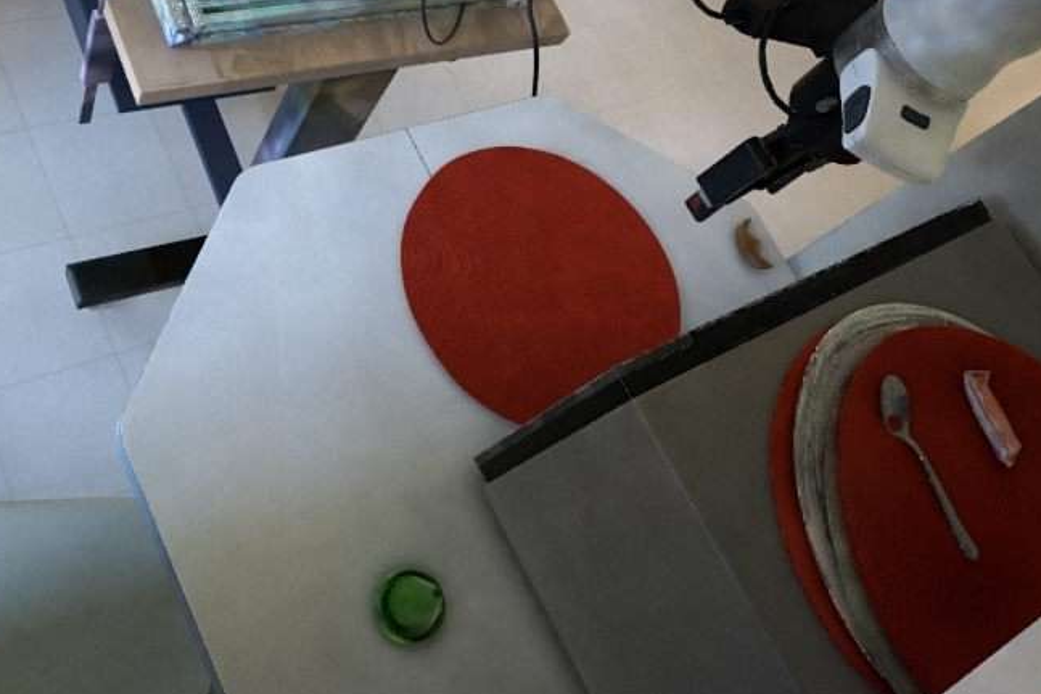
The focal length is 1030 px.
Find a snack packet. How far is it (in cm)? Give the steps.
Position in the image: (982, 404)
Opposite edges: (974, 370), (1011, 466)
Size in the image = √((1011 − 974)² + (466 − 370)²) = 103 px
Physical size ≈ 9.0 cm
Depth = focal length × physical size ÷ size in the image = 1030 × 9.0 ÷ 103 = 90.0 cm
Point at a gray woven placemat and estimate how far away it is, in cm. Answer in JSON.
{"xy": [832, 490], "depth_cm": 82.7}
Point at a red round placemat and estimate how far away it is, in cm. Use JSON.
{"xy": [565, 269], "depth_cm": 123.3}
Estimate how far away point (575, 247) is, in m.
1.253
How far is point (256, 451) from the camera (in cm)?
100.7
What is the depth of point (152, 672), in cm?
115.2
